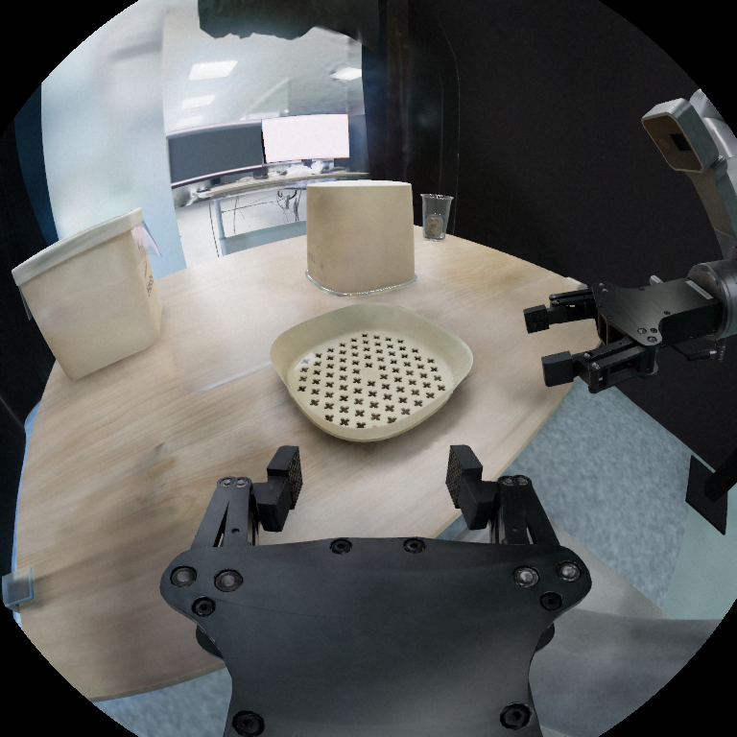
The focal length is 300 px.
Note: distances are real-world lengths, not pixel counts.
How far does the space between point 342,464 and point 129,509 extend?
0.15 m

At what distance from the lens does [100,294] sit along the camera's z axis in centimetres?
20.8

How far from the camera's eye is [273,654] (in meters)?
0.03

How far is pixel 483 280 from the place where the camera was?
407mm

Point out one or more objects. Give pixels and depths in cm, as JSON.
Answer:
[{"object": "cream container", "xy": [54, 284], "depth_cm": 16.6}, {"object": "cream perforated strainer tray", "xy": [336, 365], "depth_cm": 24.1}, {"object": "clear plastic cup", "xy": [435, 204], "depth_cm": 52.2}, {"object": "cream bin", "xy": [376, 244], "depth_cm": 32.2}]

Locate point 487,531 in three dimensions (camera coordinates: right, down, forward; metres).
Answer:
(0.201, 0.276, 0.429)

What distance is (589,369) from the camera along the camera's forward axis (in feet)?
0.43

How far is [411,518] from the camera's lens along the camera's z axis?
145 mm

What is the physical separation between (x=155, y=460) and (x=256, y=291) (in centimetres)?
26.8

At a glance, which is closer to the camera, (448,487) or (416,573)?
(416,573)

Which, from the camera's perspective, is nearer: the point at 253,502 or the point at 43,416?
the point at 253,502

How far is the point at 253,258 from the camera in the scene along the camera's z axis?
1.623 ft

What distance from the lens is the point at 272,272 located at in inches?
16.95

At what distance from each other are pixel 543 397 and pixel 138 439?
12.69 inches

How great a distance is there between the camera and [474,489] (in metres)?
0.09

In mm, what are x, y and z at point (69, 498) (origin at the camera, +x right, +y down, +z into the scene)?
(-220, 96, 125)

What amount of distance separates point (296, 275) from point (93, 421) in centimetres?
32.4

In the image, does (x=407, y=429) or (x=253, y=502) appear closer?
(x=253, y=502)
